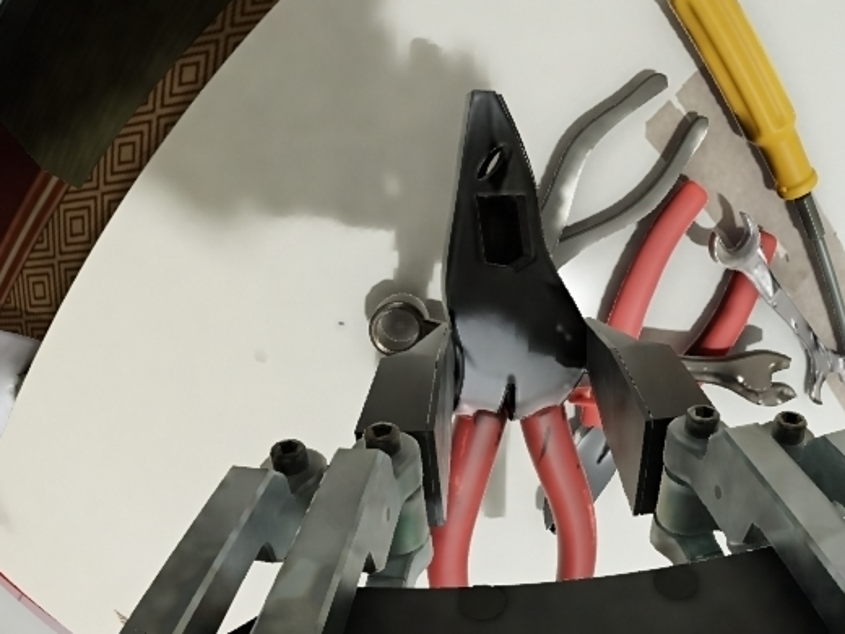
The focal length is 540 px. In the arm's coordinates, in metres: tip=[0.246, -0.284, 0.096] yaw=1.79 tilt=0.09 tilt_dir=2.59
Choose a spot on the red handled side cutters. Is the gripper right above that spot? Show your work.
Red handled side cutters: pixel (652, 257)
Going straight down, the gripper lands at: (497, 278)
Error right in the image ≈ 0.056 m
Error up in the image ≈ 0.005 m
Image right, in the arm's axes = (cos(yaw), sin(yaw)) = (cos(1.79), sin(1.79)) = (-0.217, 0.976)
Image up, in the arm's axes = (-sin(yaw), cos(yaw)) = (-0.976, -0.217)
Move = error right * image right + error up * image up = 0.056 * (-0.217, 0.976) + 0.005 * (-0.976, -0.217) = (-0.017, 0.054) m
New position = tip + move = (0.246, -0.284) + (-0.017, 0.054) = (0.229, -0.230) m
Length of the move = sqrt((-0.017)^2 + 0.054^2) = 0.057 m
Lined up (within 0.02 m)? 0.057 >= 0.02, so no
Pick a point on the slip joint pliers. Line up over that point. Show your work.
Slip joint pliers: pixel (561, 187)
Going straight down, the gripper lands at: (497, 278)
Error right in the image ≈ 0.023 m
Error up in the image ≈ 0.031 m
Image right, in the arm's axes = (cos(yaw), sin(yaw)) = (cos(1.79), sin(1.79)) = (-0.217, 0.976)
Image up, in the arm's axes = (-sin(yaw), cos(yaw)) = (-0.976, -0.217)
Move = error right * image right + error up * image up = 0.023 * (-0.217, 0.976) + 0.031 * (-0.976, -0.217) = (-0.035, 0.016) m
New position = tip + move = (0.246, -0.284) + (-0.035, 0.016) = (0.211, -0.268) m
Length of the move = sqrt((-0.035)^2 + 0.016^2) = 0.038 m
Lined up already (within 0.02 m)? 0.038 >= 0.02, so no
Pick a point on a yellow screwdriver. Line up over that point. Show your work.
Yellow screwdriver: pixel (769, 127)
Going straight down, the gripper lands at: (497, 278)
Error right in the image ≈ 0.100 m
Error up in the image ≈ 0.054 m
Image right, in the arm's axes = (cos(yaw), sin(yaw)) = (cos(1.79), sin(1.79)) = (-0.217, 0.976)
Image up, in the arm's axes = (-sin(yaw), cos(yaw)) = (-0.976, -0.217)
Move = error right * image right + error up * image up = 0.100 * (-0.217, 0.976) + 0.054 * (-0.976, -0.217) = (-0.074, 0.086) m
New position = tip + move = (0.246, -0.284) + (-0.074, 0.086) = (0.172, -0.198) m
Length of the move = sqrt((-0.074)^2 + 0.086^2) = 0.113 m
Lined up already (within 0.02 m)? 0.113 >= 0.02, so no
